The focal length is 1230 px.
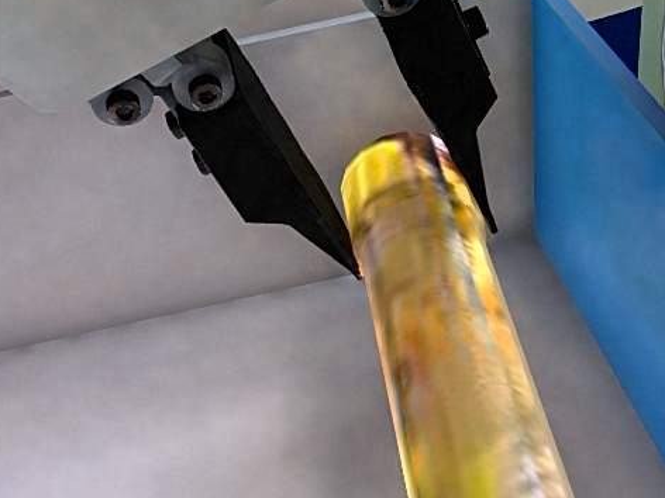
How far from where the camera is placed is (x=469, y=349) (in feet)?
0.640

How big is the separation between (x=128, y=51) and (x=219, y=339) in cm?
15.8

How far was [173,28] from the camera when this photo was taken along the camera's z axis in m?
0.118

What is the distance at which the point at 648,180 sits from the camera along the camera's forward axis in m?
0.209

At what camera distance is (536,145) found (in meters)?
0.271

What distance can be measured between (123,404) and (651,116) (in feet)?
0.402

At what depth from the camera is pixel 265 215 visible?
221mm

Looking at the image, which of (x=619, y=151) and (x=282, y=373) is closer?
(x=619, y=151)

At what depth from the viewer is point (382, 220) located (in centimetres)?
23.1

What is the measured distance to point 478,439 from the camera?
0.587 feet

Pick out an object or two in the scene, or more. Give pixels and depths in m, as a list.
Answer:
- yellow snack tube (434, 290): 0.209 m

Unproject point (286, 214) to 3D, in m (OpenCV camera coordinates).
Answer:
(-0.008, -0.006, 0.223)

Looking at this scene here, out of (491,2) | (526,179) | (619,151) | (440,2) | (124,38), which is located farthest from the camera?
(526,179)

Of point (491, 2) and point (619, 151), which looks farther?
point (491, 2)

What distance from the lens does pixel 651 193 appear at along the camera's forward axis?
209mm

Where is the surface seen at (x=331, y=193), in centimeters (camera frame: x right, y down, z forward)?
(0.0, -1.2, 27.2)

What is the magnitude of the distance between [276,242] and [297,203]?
0.184ft
